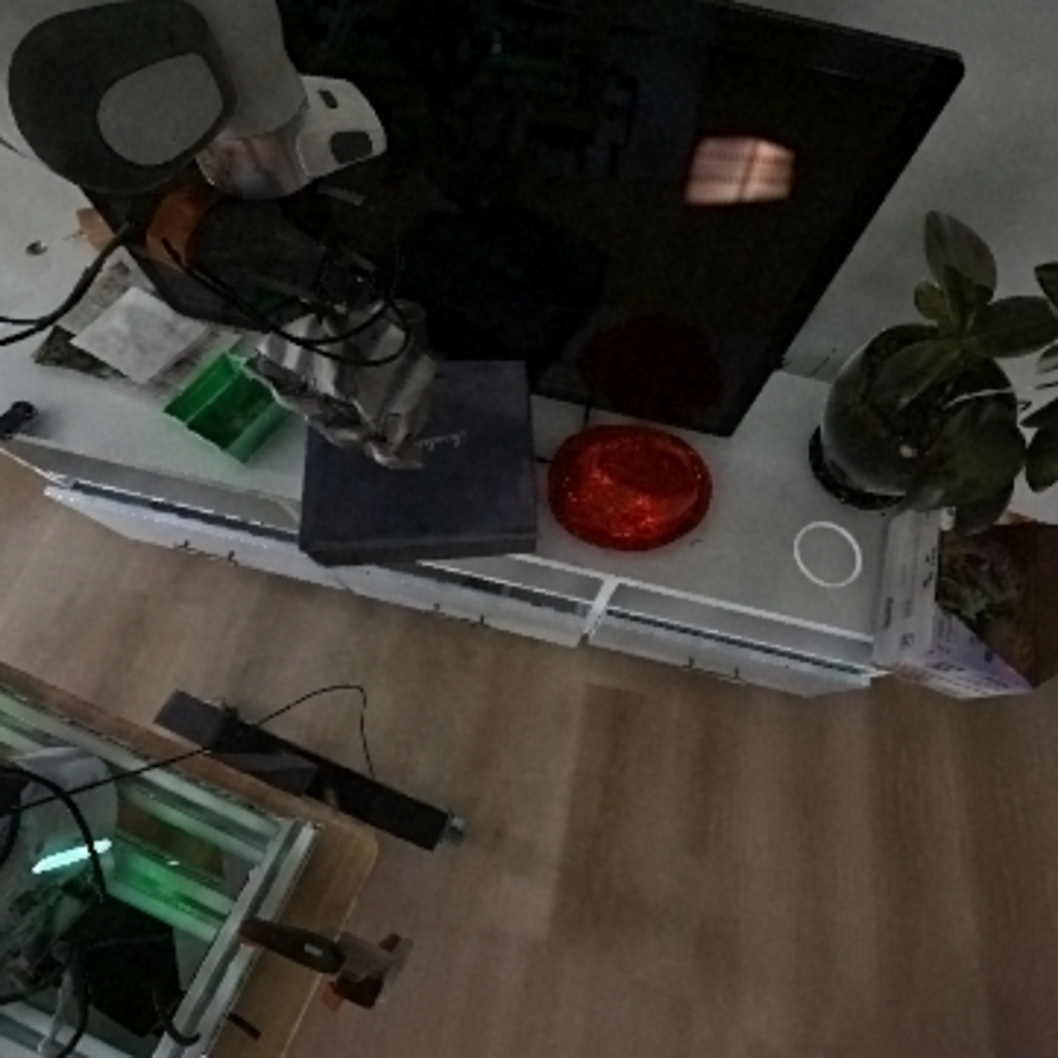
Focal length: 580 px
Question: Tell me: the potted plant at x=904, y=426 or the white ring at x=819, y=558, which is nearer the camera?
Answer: The potted plant

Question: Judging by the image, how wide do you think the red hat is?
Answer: 265 millimetres

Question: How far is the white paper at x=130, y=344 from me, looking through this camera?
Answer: 937 millimetres

